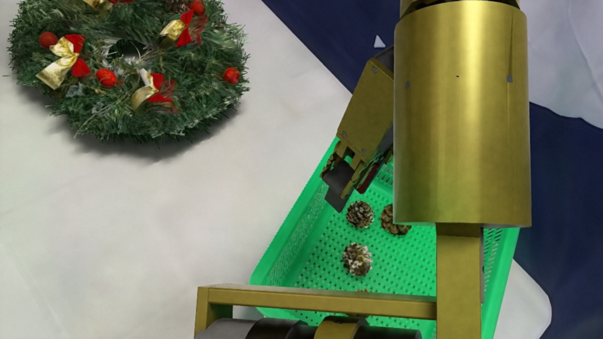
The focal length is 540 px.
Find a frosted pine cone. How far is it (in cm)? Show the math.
Position in the image: (361, 266)
Endpoints: (355, 274), (359, 243)
Apparent span = √((359 − 355)² + (274 − 243)²) = 31 px
Physical span ≈ 4.3 cm
Distance = focal length × physical span / apparent span = 540 × 4.3 / 31 = 74.9 cm
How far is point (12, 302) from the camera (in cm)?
58.7
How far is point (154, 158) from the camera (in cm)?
73.2
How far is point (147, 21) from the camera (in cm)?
78.1
